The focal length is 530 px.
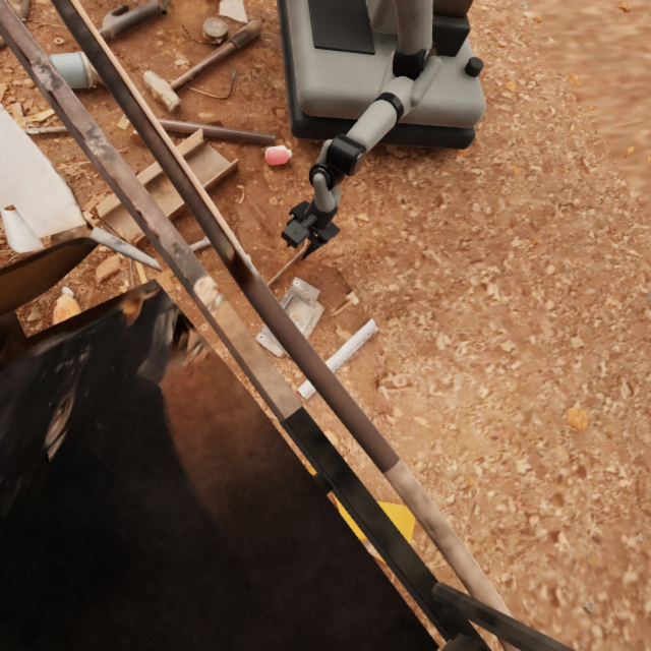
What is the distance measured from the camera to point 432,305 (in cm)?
129.0

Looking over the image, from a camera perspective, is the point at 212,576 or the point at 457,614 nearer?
the point at 212,576

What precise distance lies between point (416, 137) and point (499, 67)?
1.756 feet

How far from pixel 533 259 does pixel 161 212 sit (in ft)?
3.47

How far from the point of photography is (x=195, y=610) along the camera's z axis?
58.8cm

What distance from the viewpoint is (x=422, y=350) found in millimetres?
1240

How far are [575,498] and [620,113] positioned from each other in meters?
1.24

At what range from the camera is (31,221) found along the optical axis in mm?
643

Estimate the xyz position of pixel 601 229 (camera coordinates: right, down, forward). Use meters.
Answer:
(0.779, -0.271, 1.507)

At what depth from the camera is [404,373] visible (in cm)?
120.8

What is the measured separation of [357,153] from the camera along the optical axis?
991mm

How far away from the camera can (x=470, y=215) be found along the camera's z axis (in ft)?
4.65

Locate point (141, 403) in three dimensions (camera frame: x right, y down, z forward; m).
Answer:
(-0.215, 0.091, 0.626)

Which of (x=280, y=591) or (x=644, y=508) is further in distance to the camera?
(x=644, y=508)

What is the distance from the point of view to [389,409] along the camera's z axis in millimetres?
1170

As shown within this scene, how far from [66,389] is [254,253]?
67.7 cm

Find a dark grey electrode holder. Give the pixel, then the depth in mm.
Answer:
(145,12), 1366 mm

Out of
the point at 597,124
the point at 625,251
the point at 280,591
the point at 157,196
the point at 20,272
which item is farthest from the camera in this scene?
the point at 597,124
